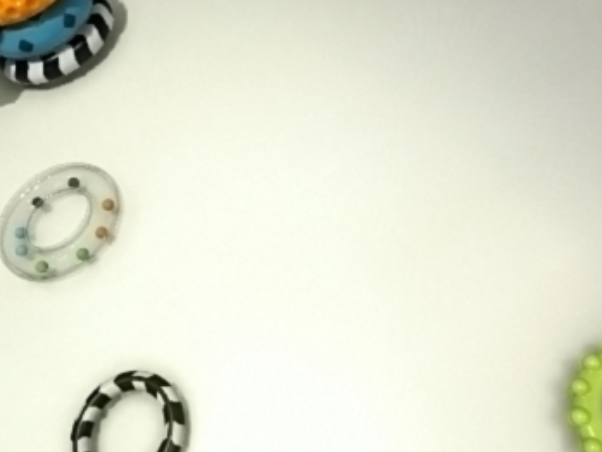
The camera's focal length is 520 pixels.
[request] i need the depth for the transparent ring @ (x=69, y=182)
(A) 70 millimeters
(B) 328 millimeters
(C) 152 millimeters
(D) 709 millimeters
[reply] (B) 328 millimeters
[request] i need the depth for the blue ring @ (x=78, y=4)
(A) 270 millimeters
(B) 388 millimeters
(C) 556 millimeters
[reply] (B) 388 millimeters
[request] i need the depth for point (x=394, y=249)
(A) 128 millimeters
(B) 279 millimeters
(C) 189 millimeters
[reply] (B) 279 millimeters
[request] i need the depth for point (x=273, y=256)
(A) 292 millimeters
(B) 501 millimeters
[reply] (A) 292 millimeters
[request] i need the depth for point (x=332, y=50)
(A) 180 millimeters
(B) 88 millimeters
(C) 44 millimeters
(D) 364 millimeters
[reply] (D) 364 millimeters
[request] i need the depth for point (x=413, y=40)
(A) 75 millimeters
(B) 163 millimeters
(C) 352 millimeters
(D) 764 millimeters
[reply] (C) 352 millimeters
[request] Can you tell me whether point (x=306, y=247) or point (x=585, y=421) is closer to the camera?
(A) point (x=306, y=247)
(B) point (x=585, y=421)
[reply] (B) point (x=585, y=421)
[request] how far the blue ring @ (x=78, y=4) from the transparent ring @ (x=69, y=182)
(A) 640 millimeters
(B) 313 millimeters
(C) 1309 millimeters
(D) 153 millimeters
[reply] (D) 153 millimeters
